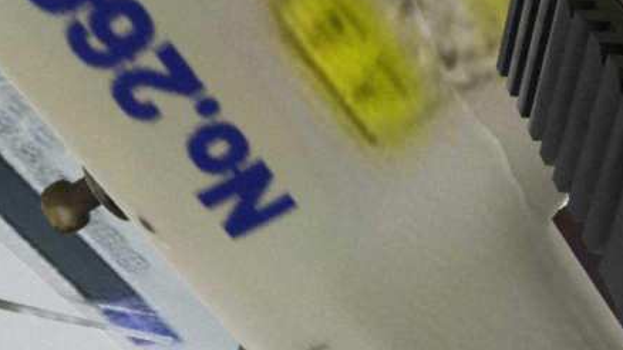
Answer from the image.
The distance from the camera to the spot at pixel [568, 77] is 8.2 centimetres.
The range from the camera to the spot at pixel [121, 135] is 21.1 centimetres.
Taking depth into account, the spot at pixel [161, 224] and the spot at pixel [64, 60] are 4.4 centimetres apart.
